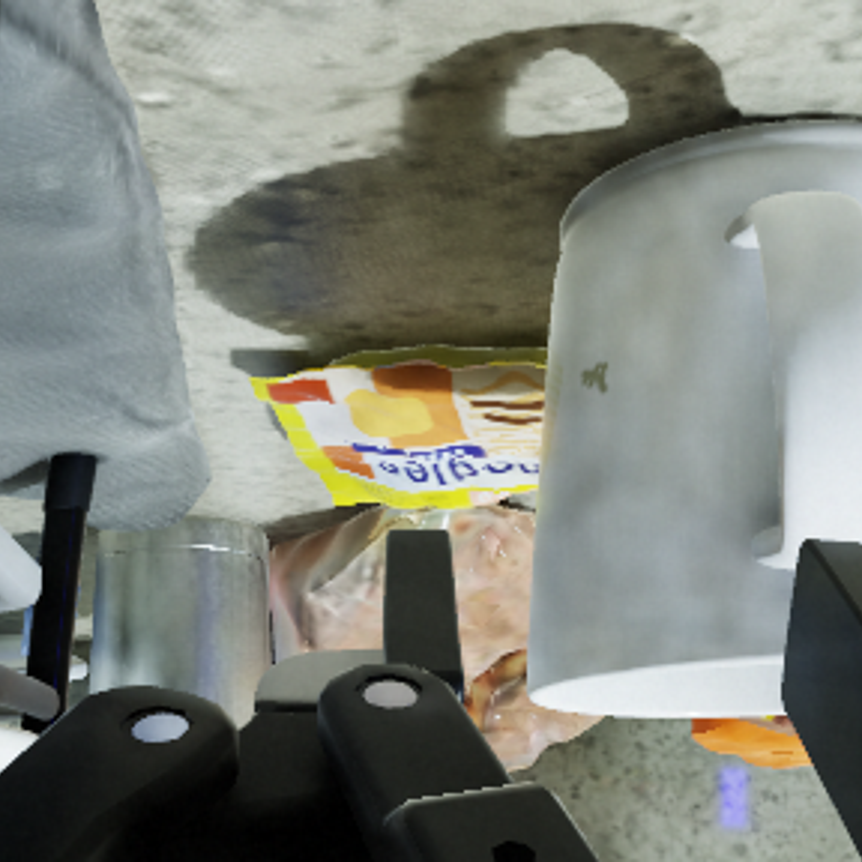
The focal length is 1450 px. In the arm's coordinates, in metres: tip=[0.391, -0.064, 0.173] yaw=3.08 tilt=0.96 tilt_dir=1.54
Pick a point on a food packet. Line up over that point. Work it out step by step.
Food packet: at (336, 432)
Spot straight below the gripper: above the picture
Gap right in the picture ~ -0.035 m
Gap up in the picture ~ -0.225 m
Picture right, in the arm's axes = (cos(yaw), sin(yaw)) = (cos(3.08), sin(3.08)) = (-0.998, 0.062)
Picture up, in the arm's axes = (-sin(yaw), cos(yaw)) = (-0.062, -0.998)
Move = gap right * picture right + gap up * picture up = -0.035 * (-0.998, 0.062) + (-0.225) * (-0.062, -0.998) = (0.049, 0.222) m
New position = tip + move = (0.391, -0.064) + (0.049, 0.222) = (0.440, 0.158) m
Length of the move = sqrt(0.049**2 + 0.222**2) = 0.227 m
Lined up to begin with (within 0.02 m)? 0.227 >= 0.02, so no
